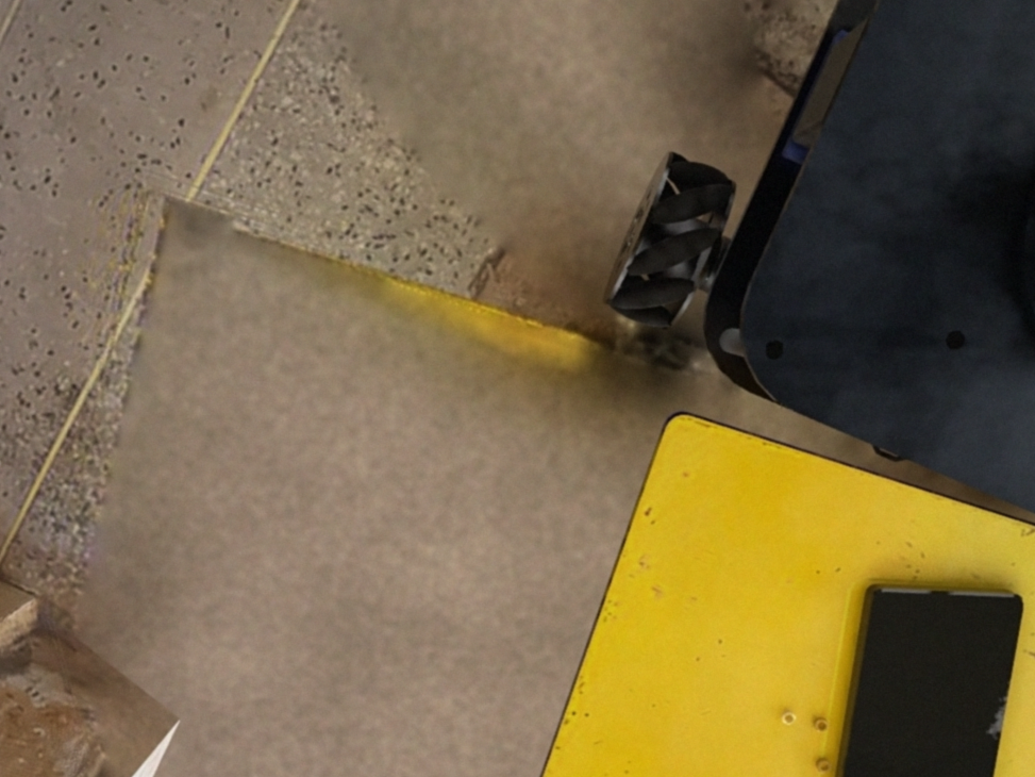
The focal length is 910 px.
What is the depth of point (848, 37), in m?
0.656
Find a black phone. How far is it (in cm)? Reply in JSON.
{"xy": [928, 695], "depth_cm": 40.4}
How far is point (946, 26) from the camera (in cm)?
58.0
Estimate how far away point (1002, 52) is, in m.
0.584
